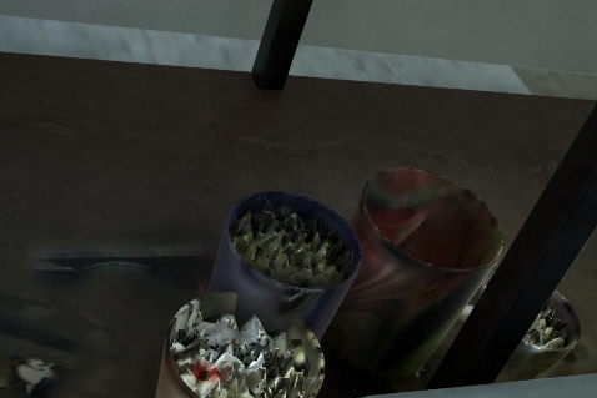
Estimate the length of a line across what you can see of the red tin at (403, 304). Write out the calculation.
Actual size ≈ 25.4 cm
Endpoints: (378, 377), (447, 178)
Size in pixels = √((447 - 378)² + (377 - 178)²) = 211 px
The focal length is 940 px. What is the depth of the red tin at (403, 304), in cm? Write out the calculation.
Depth = focal length × actual size / size in pixels = 940 × 25.4 / 211 = 113.2 cm
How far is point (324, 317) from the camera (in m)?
0.972
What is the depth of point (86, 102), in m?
1.341
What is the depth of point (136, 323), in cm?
106.9
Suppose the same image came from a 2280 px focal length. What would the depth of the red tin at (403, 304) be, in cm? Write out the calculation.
Depth = focal length × actual size / size in pixels = 2280 × 25.4 / 211 = 274.5 cm
